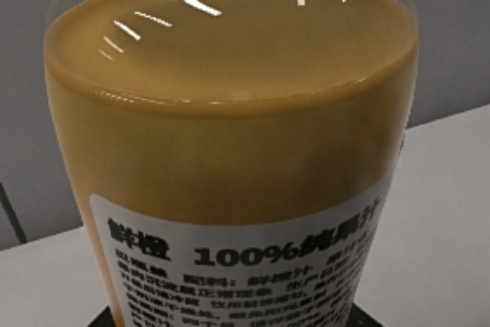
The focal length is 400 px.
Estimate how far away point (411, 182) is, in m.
0.241
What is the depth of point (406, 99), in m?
0.045
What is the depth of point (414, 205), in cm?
22.6
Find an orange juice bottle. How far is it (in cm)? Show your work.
Location: (234, 282)
Edges: (64, 162), (398, 162)
Size in the image = 398 − 64 = 334 px
Physical size ≈ 4.1 cm
Depth = focal length × physical size / size in the image = 400 × 4.1 / 334 = 4.9 cm
